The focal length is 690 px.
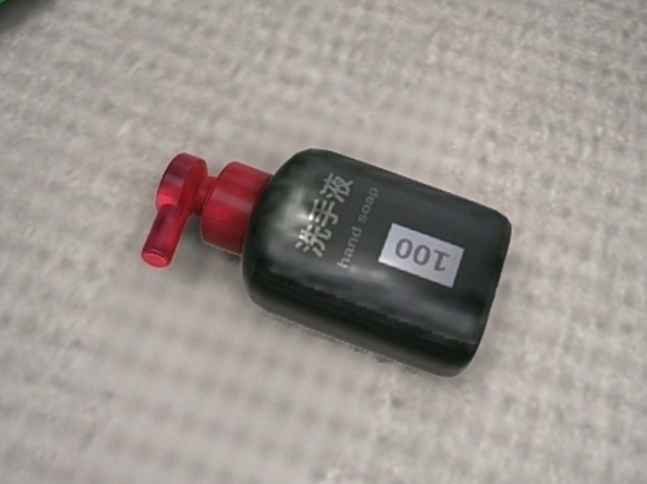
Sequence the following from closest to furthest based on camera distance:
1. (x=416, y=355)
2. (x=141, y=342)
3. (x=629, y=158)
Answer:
1. (x=416, y=355)
2. (x=141, y=342)
3. (x=629, y=158)

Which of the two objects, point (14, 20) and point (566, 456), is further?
point (14, 20)

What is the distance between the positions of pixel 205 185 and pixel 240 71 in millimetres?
67

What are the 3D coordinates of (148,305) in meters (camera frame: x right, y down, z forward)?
(-0.054, 0.019, 0.215)

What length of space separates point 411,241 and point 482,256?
20 millimetres

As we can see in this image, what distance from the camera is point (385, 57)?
0.848 feet

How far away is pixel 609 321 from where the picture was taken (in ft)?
0.717

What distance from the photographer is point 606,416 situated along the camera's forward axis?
0.676ft

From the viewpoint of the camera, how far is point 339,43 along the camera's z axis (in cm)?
26.0

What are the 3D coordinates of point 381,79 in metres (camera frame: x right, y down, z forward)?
(0.022, -0.061, 0.254)

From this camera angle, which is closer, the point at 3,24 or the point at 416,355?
the point at 416,355

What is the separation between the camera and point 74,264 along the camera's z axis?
0.219m

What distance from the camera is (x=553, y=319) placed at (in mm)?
218

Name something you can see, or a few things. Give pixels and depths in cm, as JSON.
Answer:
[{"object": "black pump bottle", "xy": [381, 265], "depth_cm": 18.5}]

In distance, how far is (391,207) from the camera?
0.192 metres

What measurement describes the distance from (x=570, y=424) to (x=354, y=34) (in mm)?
159

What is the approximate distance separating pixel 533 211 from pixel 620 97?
0.064 meters

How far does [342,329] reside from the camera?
0.626 ft
